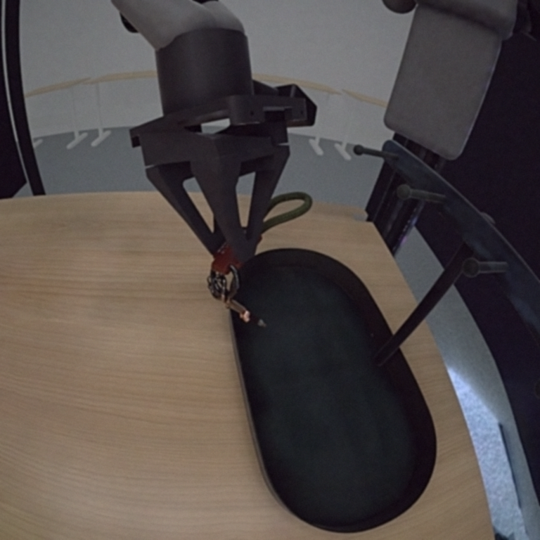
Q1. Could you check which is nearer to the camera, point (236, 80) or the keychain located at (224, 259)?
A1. Point (236, 80).

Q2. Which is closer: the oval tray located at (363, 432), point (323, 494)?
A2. Point (323, 494).

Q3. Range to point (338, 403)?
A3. 22.5 cm.

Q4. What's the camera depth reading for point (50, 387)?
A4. 18.3 cm.

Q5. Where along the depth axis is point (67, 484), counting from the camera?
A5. 12.9 cm.

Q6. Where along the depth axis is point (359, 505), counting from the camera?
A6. 15.7 cm.

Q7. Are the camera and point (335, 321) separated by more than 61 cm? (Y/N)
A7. N.

